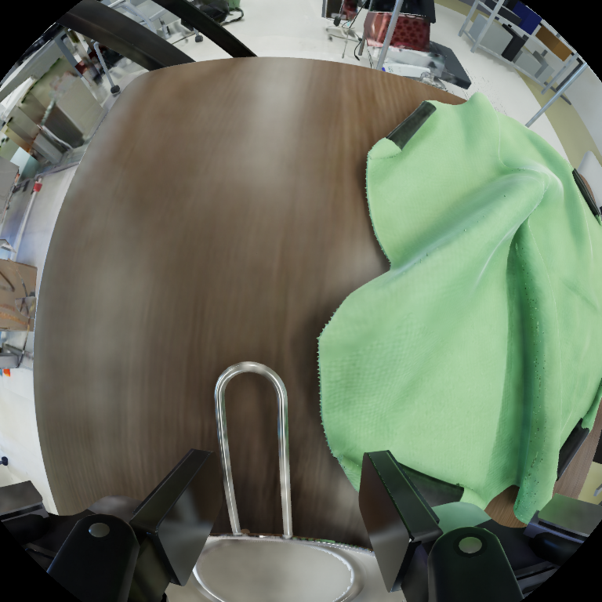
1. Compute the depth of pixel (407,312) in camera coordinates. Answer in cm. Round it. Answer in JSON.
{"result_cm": 7}
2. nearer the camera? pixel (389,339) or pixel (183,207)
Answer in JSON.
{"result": "pixel (389,339)"}
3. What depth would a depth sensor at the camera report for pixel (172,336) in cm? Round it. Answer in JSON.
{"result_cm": 10}
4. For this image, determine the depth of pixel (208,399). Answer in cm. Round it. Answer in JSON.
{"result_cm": 9}
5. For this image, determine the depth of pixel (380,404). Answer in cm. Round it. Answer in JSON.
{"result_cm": 9}
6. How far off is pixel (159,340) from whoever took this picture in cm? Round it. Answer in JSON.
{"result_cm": 10}
